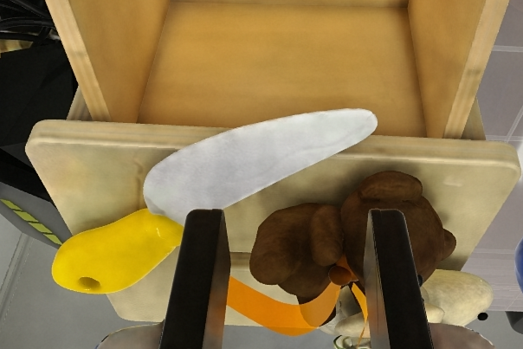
How much further along its pointing direction must the tool tip go to reach the level of the toy knife at pixel (302, 138)? Use cm. Leave out the unit.
3.6

Which direction and how far sideways to align the fingertips with the surface at (461, 51)? Use cm. Leave out the unit. Count right as positive.
4.5

What's the z-distance of the surface at (461, 51) from the camera? Use cm. Leave out the unit.
15.6

